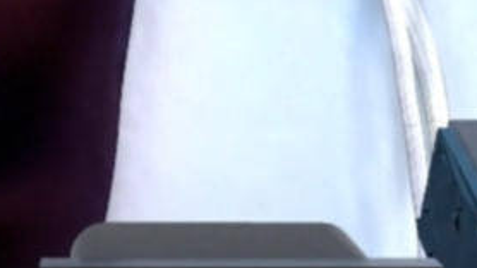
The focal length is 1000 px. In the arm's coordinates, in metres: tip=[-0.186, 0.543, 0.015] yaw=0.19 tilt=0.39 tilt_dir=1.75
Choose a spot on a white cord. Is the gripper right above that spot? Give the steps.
White cord: pixel (402, 4)
Where the gripper would land: (138, 98)
Gap right in the image: about 0.063 m
Gap up in the image: about 0.024 m
Image right, in the arm's axes = (cos(yaw), sin(yaw)) = (cos(0.19), sin(0.19)) = (0.982, 0.189)
Image up, in the arm's axes = (-sin(yaw), cos(yaw)) = (-0.189, 0.982)
Move = gap right * image right + gap up * image up = 0.063 * (0.982, 0.189) + 0.024 * (-0.189, 0.982) = (0.057, 0.035) m
Target = tip + move = (-0.186, 0.543) + (0.057, 0.035) = (-0.129, 0.578) m
Distance to move = sqrt(0.057^2 + 0.035^2) = 0.067 m
Lined up (within 0.02 m)? 0.067 >= 0.02, so no
